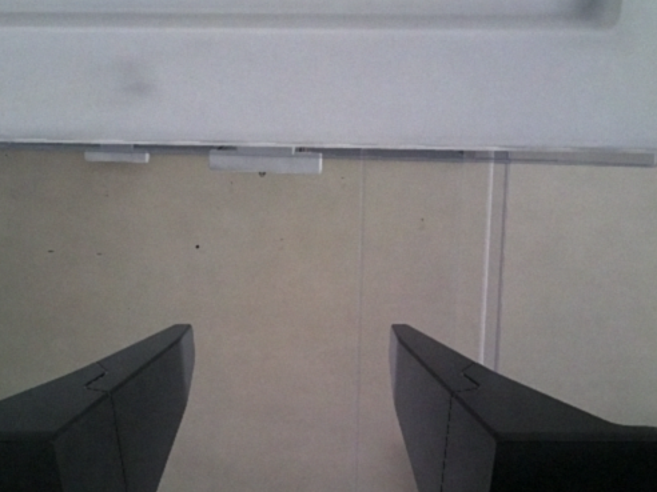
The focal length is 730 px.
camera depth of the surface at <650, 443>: 0.102 metres.
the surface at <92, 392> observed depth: 0.120 metres.
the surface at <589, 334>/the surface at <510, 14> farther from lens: The surface at <589, 334>.
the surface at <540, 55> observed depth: 0.126 metres.
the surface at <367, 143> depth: 0.130 metres.
